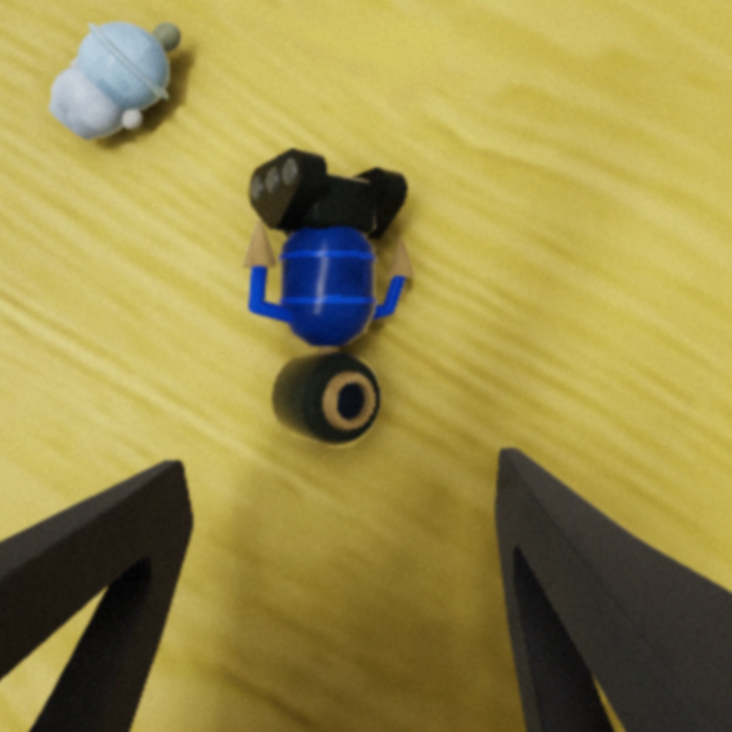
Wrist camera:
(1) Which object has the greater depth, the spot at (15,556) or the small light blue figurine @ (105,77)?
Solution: When the spot at (15,556) and the small light blue figurine @ (105,77) are compared by camera distance, the farther is the small light blue figurine @ (105,77).
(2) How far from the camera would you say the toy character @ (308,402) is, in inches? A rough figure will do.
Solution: Seen from the camera, the toy character @ (308,402) lies at a depth of 4 inches.
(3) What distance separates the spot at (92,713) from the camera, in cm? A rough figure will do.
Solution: The range from the camera to the spot at (92,713) is 8 centimetres.
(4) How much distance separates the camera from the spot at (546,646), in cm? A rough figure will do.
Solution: Seen from the camera, the spot at (546,646) lies at a depth of 7 centimetres.
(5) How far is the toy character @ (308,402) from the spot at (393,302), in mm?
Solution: A string stretched from the toy character @ (308,402) to the spot at (393,302) would measure 34 millimetres.
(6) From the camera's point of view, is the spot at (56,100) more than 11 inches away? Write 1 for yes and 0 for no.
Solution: 0
